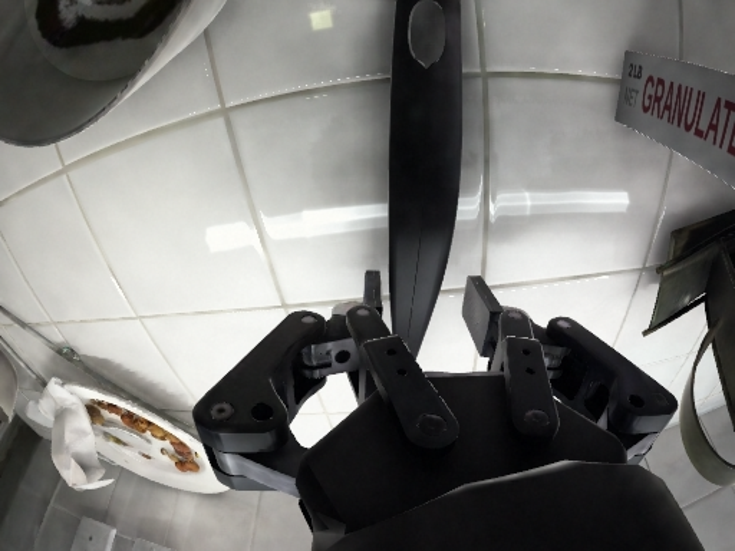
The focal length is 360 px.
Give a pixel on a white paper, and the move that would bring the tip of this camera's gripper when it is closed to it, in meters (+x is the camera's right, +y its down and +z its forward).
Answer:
[76,436], offset (-0.286, 0.137, 0.054)

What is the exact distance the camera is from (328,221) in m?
0.170

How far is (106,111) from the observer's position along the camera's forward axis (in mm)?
74

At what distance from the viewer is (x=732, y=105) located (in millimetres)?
62

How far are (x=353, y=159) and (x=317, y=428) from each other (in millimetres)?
221

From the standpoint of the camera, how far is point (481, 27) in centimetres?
11.6

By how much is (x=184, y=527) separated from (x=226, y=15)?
467mm

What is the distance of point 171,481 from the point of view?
34.1 cm

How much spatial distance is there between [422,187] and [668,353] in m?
0.279

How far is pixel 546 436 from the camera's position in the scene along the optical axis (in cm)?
6.8

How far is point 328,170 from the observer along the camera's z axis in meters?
0.155

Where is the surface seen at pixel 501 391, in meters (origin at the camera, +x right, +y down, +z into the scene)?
(0.037, 0.032, 0.091)

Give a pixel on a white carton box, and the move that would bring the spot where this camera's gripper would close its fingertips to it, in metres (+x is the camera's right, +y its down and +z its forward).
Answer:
(699, 105), offset (0.089, -0.067, -0.095)

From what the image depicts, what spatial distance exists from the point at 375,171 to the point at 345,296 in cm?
7.2

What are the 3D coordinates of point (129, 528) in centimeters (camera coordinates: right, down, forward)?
(-29.1, 31.0, 29.7)

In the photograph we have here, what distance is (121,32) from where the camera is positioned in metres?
0.103

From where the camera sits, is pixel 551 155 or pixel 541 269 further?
pixel 541 269

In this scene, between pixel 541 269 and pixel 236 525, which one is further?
pixel 236 525

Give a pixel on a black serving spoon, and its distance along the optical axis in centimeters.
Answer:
(417, 99), 11.6 centimeters
